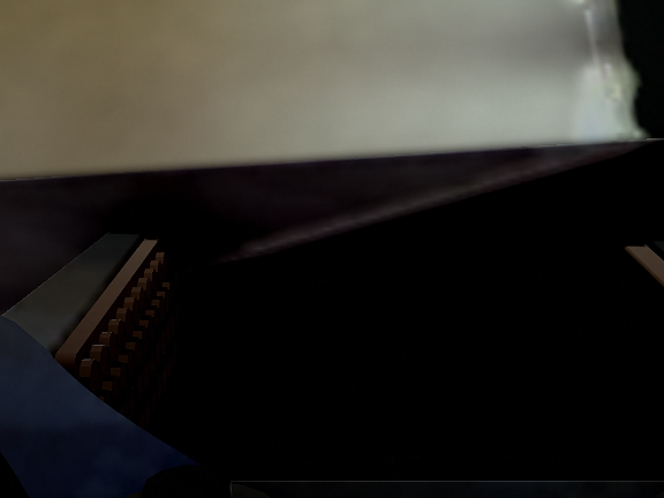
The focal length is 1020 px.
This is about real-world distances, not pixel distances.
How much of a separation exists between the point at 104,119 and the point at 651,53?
7.4 centimetres

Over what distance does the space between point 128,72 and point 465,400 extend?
0.301 feet

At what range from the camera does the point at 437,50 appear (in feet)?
0.455

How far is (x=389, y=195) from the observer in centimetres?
13.8

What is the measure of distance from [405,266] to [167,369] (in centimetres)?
3.9

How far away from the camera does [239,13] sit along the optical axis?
0.480 feet

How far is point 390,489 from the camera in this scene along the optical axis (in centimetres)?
6.9

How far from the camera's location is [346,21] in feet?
0.470

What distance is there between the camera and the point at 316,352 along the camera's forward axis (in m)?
0.181

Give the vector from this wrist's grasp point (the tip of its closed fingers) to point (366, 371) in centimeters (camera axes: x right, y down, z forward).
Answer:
(-0.2, 1.8, 3.3)

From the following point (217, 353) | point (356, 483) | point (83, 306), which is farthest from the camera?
point (217, 353)

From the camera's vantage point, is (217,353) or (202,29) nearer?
(202,29)

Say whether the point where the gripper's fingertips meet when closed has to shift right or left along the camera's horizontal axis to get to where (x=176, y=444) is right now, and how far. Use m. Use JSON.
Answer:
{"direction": "left", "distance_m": 0.038}

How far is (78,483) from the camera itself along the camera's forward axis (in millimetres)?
60

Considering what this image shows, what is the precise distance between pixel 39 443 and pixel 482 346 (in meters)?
0.122

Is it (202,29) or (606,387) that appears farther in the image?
(606,387)

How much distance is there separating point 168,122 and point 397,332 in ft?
0.192

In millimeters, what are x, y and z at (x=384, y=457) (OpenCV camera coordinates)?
(10, 39, 191)

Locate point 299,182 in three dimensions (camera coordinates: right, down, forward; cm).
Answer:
(-0.4, -0.9, 13.6)

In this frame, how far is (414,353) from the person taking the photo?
0.595ft

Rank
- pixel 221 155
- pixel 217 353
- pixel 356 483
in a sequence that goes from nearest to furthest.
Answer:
pixel 356 483 < pixel 221 155 < pixel 217 353

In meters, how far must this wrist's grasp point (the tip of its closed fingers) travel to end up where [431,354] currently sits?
0.032

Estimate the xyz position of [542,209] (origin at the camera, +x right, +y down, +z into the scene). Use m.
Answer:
(0.029, -0.005, 0.141)

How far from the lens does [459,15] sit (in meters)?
0.141

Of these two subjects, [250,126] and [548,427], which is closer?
[250,126]

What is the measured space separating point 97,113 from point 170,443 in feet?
0.262

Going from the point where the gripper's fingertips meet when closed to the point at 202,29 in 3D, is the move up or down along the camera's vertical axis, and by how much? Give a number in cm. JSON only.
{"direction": "up", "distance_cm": 3.6}
